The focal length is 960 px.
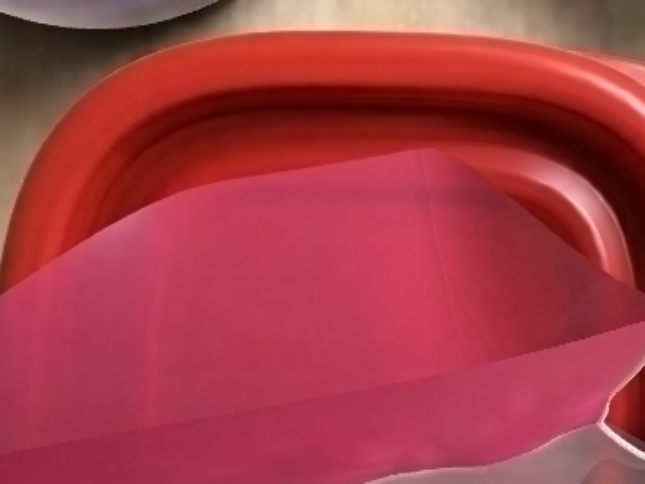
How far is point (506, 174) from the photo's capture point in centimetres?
8.5

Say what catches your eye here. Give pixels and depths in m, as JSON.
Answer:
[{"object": "pink plastic bag", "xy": [376, 389], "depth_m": 0.060}]

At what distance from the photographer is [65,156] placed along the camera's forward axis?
0.280ft

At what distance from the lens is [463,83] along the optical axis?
81 millimetres

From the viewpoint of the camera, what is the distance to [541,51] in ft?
0.265

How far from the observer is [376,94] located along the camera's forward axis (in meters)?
0.084
